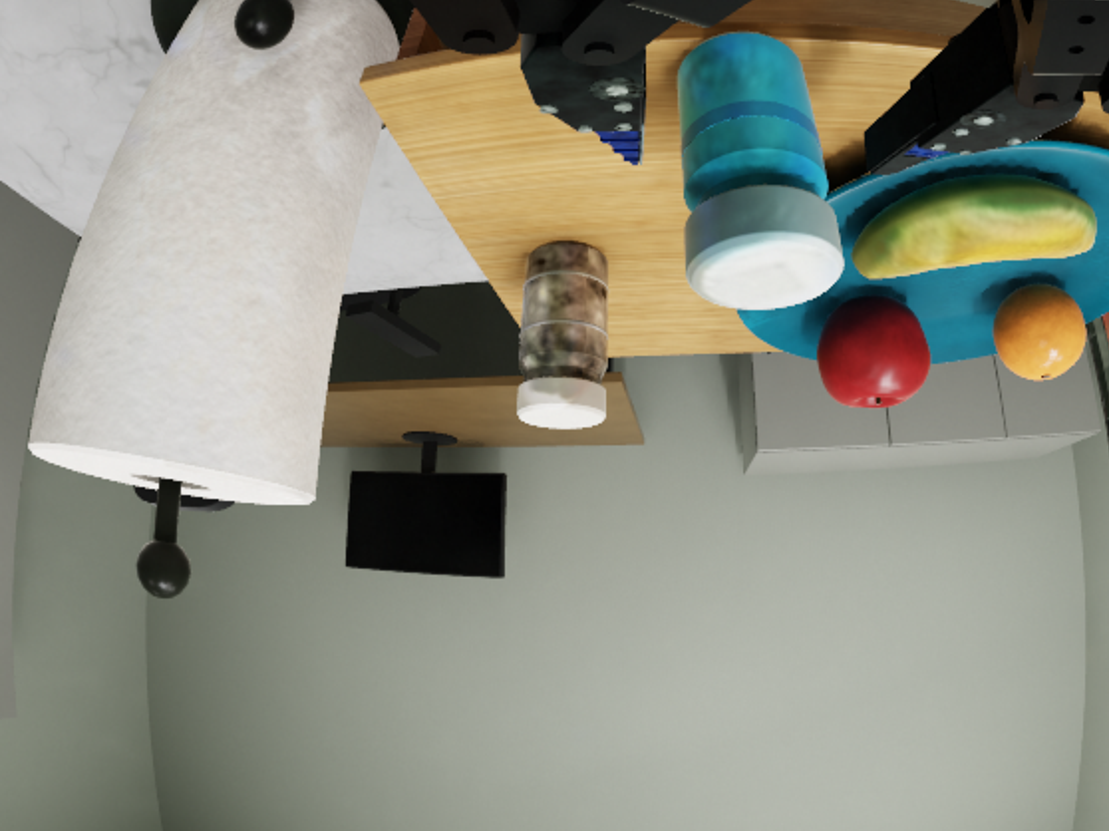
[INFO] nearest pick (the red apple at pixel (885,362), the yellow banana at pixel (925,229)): the yellow banana
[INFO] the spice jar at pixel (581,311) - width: 4.1 cm
